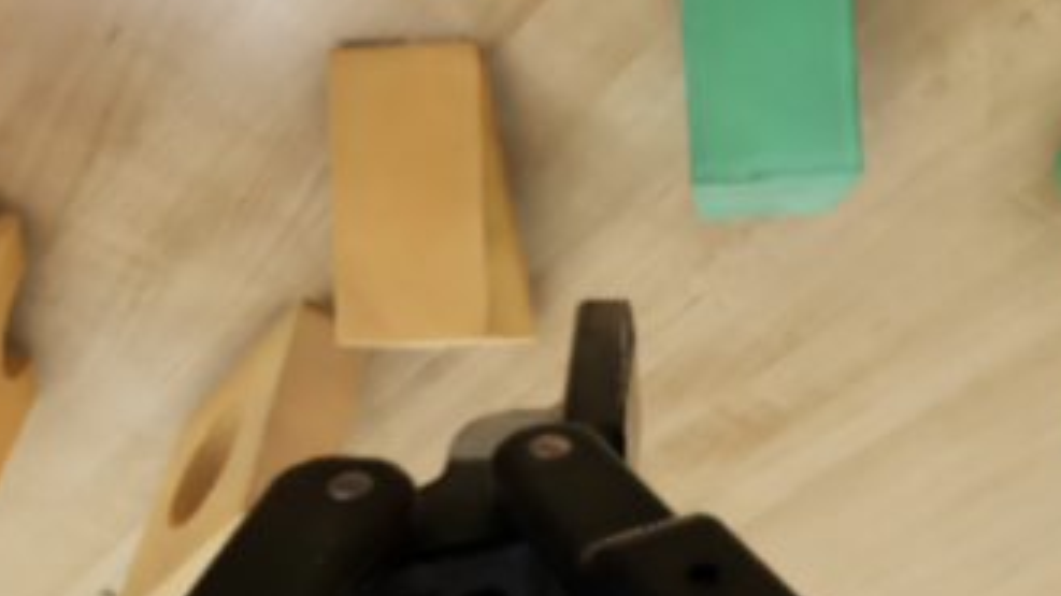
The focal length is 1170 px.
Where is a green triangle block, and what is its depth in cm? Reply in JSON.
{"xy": [782, 27], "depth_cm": 24.9}
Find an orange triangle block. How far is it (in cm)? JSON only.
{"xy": [430, 194], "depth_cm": 28.0}
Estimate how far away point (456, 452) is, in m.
0.12
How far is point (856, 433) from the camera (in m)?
0.39
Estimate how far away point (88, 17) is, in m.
0.28
